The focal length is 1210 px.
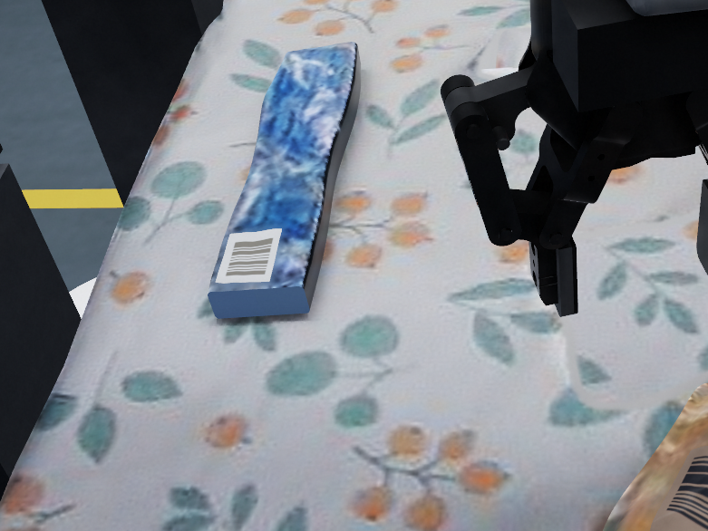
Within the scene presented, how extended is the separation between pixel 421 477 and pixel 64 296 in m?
0.39

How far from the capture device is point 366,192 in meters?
0.68

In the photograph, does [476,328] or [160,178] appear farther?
[160,178]

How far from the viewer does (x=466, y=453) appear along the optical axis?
0.53m

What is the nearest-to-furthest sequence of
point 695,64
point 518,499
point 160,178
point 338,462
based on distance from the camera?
point 695,64 → point 518,499 → point 338,462 → point 160,178

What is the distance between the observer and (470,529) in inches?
19.87

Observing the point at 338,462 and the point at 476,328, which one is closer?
the point at 338,462

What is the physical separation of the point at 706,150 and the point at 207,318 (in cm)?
30.5

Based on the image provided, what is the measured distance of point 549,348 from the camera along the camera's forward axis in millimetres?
571

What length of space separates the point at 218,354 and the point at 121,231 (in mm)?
125

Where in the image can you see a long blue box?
(323, 104)

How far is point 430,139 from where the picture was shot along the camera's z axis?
0.71 m

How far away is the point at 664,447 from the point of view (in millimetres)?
490

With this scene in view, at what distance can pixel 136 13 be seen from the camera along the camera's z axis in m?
1.11

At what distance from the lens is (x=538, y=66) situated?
38.4 cm

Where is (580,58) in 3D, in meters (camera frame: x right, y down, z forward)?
(0.057, -0.052, 0.299)

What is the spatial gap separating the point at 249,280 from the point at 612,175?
0.676 ft

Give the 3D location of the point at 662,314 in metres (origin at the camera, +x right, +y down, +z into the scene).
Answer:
(0.148, 0.024, 0.573)
